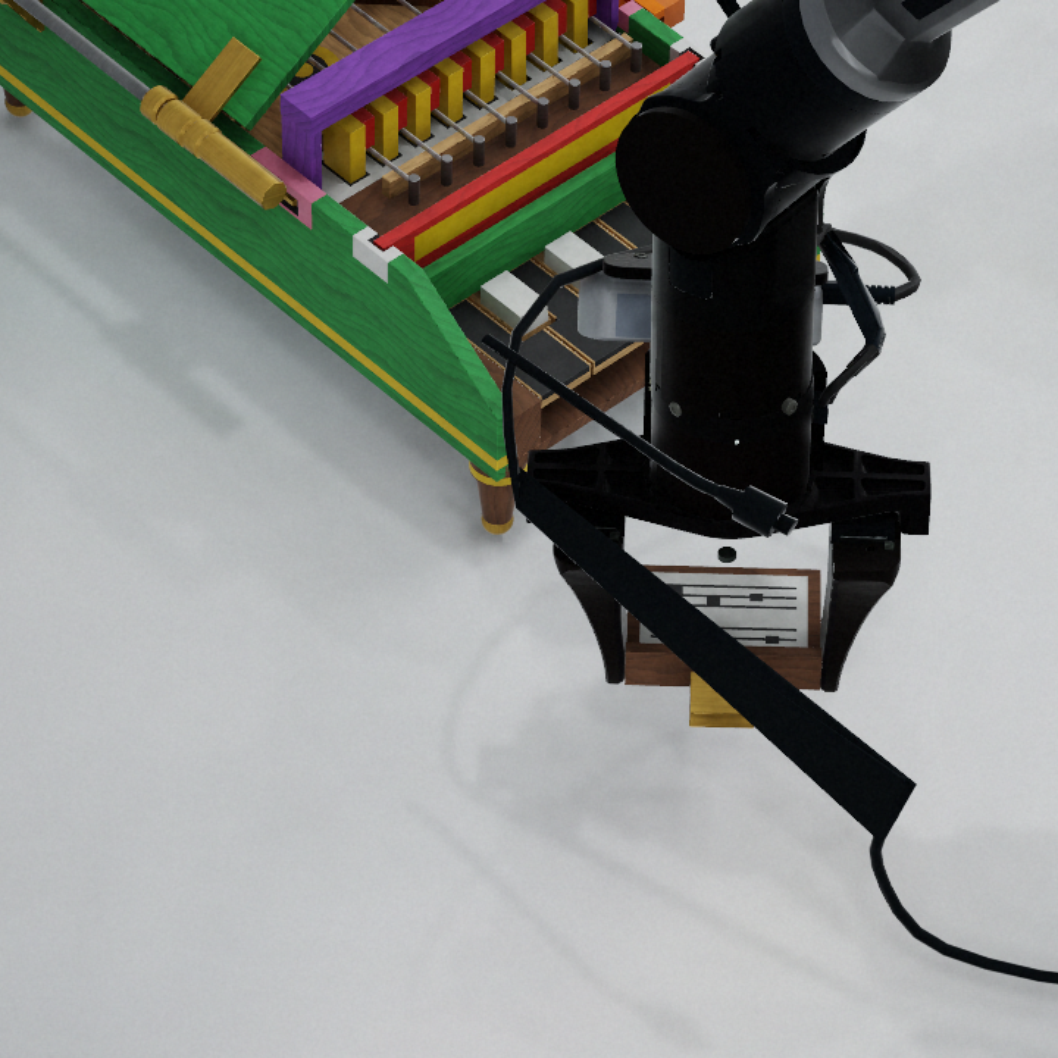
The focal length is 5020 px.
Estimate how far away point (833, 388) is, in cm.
176.6
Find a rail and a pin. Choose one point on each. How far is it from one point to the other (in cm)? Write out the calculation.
Rail: at (378, 66), depth ≈ 193.9 cm
Pin: at (225, 165), depth ≈ 192.5 cm
Difference in the image plane ≈ 6.9 cm
Depth difference = 193.9 − 192.5 = 1.4 cm
Straight-line distance = √(difference in the image plane² + depth difference²) = √(6.9² + 1.4²) = 7.0 cm
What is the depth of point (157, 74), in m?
1.98
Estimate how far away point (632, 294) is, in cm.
183.1
